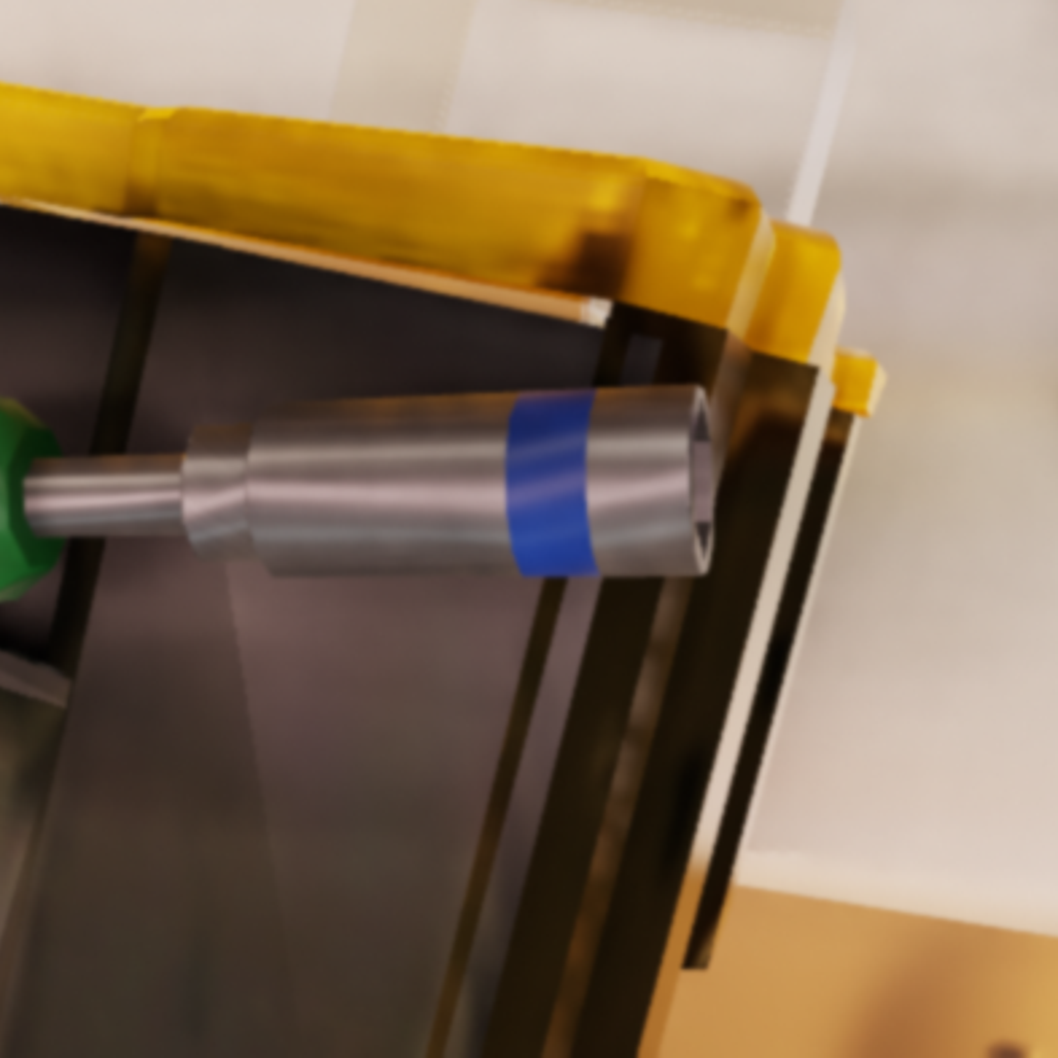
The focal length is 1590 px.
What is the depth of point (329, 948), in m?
0.188
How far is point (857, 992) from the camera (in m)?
0.484
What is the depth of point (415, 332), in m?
0.182
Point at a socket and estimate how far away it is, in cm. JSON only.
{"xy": [553, 485], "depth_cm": 15.5}
